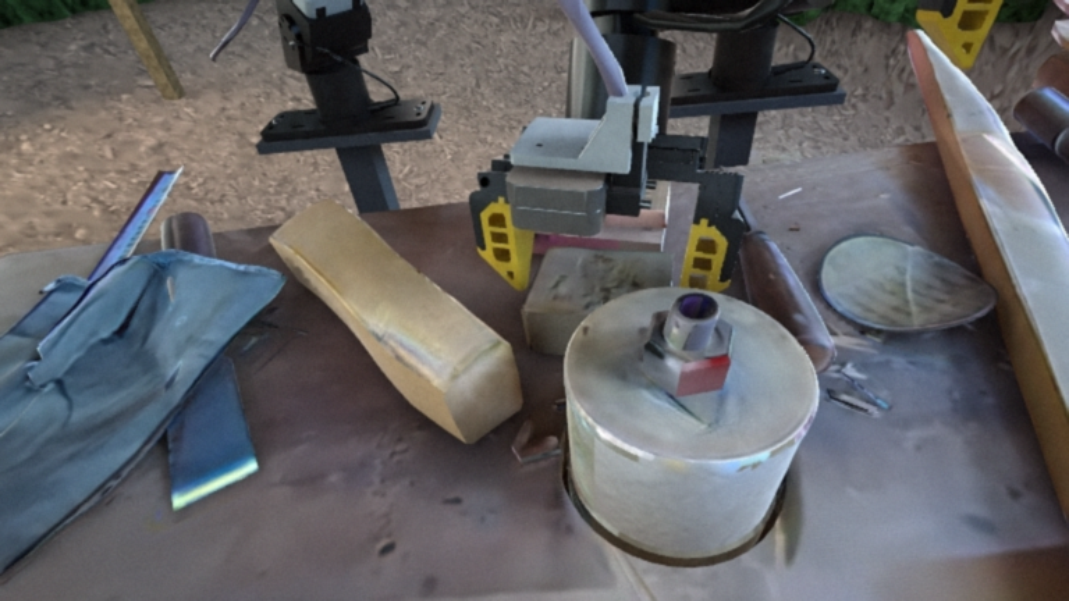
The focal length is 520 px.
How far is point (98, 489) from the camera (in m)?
0.28
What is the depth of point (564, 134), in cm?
23.2
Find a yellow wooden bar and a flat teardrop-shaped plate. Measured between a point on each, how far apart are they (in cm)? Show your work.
Yellow wooden bar: at (327, 239), depth ≈ 35.0 cm
Flat teardrop-shaped plate: at (852, 284), depth ≈ 34.4 cm
Gap across the image ≈ 35.0 cm
Depth gap = 35.0 - 34.4 = 0.6 cm
Straight-line distance = √(gap across the image² + depth gap²) = √(35.0² + 0.6²) = 35.0 cm
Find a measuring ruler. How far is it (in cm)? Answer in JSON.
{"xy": [124, 249], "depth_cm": 46.9}
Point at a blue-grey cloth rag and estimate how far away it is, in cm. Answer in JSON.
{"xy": [113, 334], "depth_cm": 36.4}
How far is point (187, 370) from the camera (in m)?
0.32
